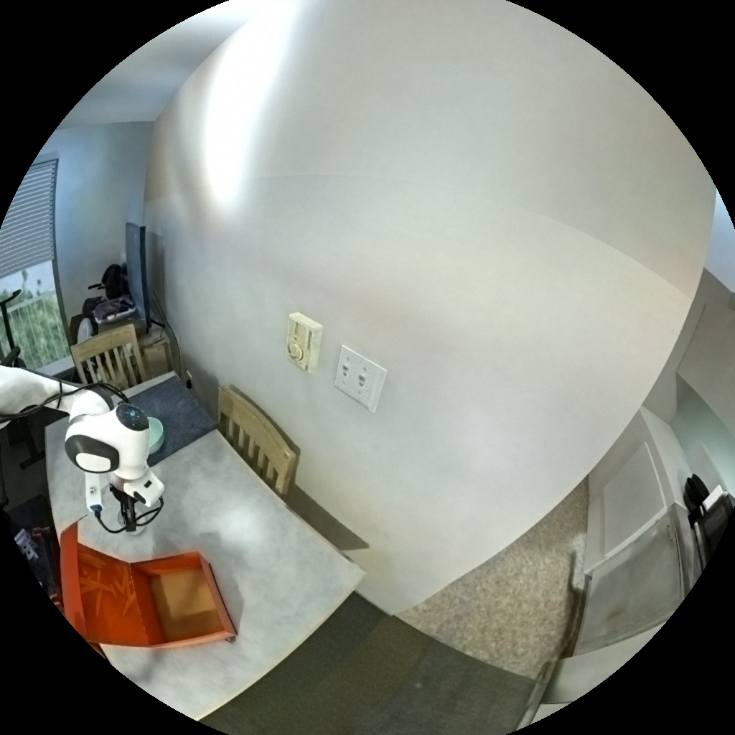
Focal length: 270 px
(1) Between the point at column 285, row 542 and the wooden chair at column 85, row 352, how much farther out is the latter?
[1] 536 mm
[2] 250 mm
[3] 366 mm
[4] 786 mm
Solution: 2
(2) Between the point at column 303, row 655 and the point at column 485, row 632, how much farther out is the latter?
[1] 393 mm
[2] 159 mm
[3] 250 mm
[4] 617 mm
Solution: 2
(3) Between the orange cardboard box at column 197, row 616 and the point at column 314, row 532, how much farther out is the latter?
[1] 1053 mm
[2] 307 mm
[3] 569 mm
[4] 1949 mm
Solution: 2
